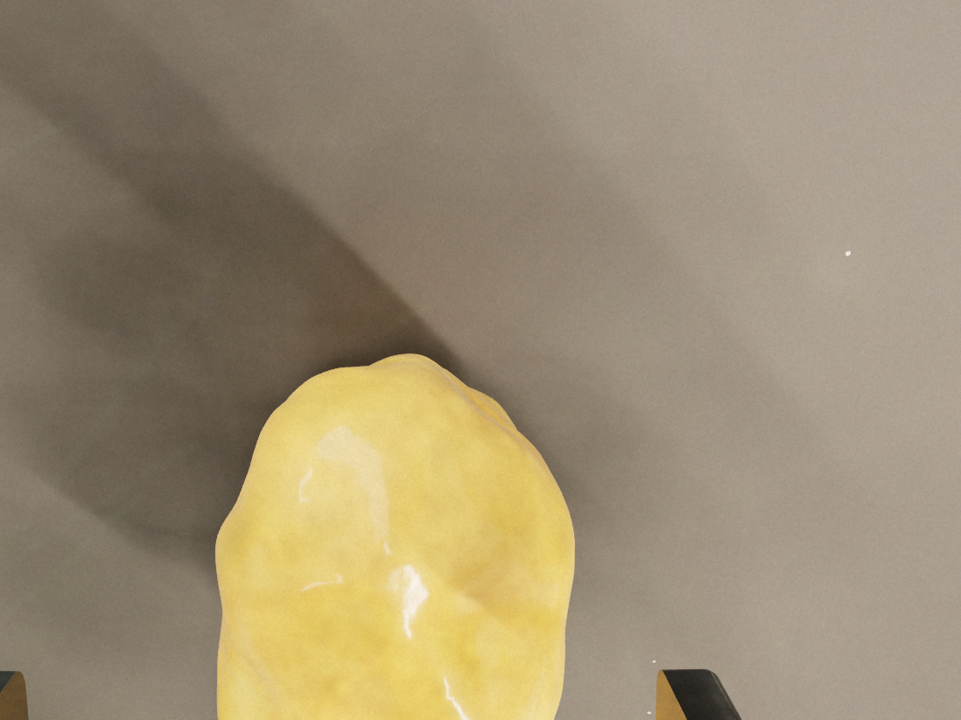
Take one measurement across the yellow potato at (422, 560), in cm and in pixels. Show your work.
Physical size: about 5.6 cm
Edge pixels: (215, 560), (575, 560)
Apparent size = 575 - 215 = 360 px
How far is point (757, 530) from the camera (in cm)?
23.3
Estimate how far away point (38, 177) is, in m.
0.183
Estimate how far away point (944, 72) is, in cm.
17.3
